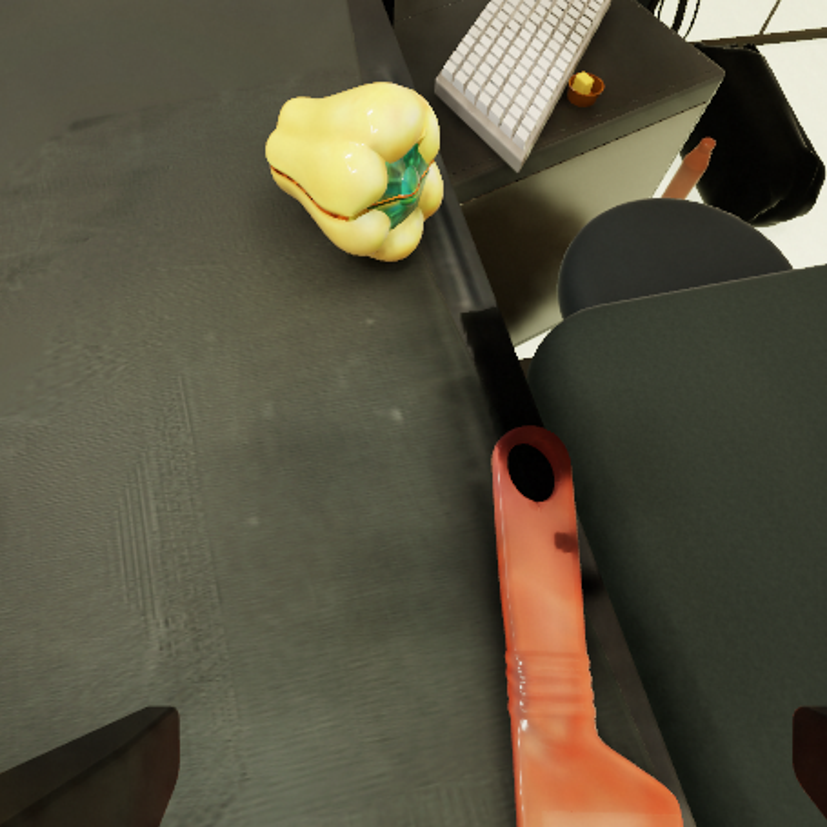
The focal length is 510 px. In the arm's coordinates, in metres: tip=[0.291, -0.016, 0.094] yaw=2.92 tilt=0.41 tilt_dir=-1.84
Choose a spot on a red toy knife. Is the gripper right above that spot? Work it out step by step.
Red toy knife: at (558, 817)
Going straight down, the gripper lands at: (437, 705)
Offset right in the picture ~ 0.027 m
Offset up in the picture ~ -0.023 m
Picture right, in the arm's axes = (cos(yaw), sin(yaw)) = (cos(2.92), sin(2.92)) = (-0.976, 0.220)
Picture up, in the arm's axes = (-sin(yaw), cos(yaw)) = (-0.220, -0.976)
Move = offset right * picture right + offset up * picture up = 0.027 * (-0.976, 0.220) + (-0.023) * (-0.220, -0.976) = (-0.021, 0.028) m
New position = tip + move = (0.291, -0.016) + (-0.021, 0.028) = (0.270, 0.012) m
Length of the move = sqrt((-0.021)**2 + 0.028**2) = 0.035 m
Lined up (within 0.02 m)? 0.035 >= 0.02, so no
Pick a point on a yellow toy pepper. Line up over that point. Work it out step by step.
Yellow toy pepper: at (366, 135)
Going straight down, the gripper lands at: (437, 705)
Offset right in the picture ~ -0.019 m
Offset up in the picture ~ 0.148 m
Picture right, in the arm's axes = (cos(yaw), sin(yaw)) = (cos(2.92), sin(2.92)) = (-0.976, 0.220)
Picture up, in the arm's axes = (-sin(yaw), cos(yaw)) = (-0.220, -0.976)
Move = offset right * picture right + offset up * picture up = -0.019 * (-0.976, 0.220) + 0.148 * (-0.220, -0.976) = (-0.014, -0.149) m
New position = tip + move = (0.291, -0.016) + (-0.014, -0.149) = (0.277, -0.165) m
Length of the move = sqrt((-0.014)**2 + (-0.149)**2) = 0.150 m
Lined up already (within 0.02 m)? 0.150 >= 0.02, so no
